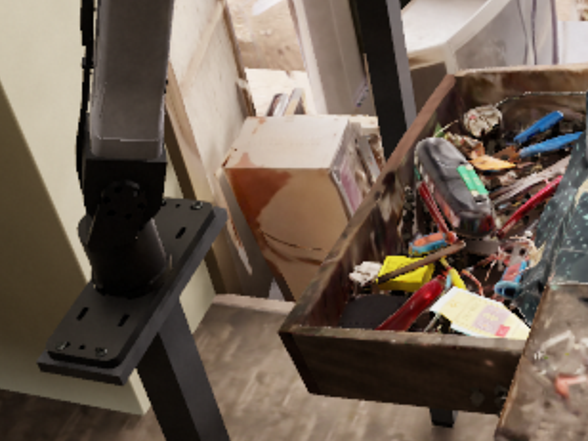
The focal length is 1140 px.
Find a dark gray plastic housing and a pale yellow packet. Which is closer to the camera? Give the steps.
Dark gray plastic housing: at (432, 163), depth ≈ 123.9 cm
Pale yellow packet: at (480, 314), depth ≈ 105.8 cm
Compare the depths: 105.8 < 123.9
Closer to the camera: pale yellow packet
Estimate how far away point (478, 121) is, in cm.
136.3
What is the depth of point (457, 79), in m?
1.384
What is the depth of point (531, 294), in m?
1.075
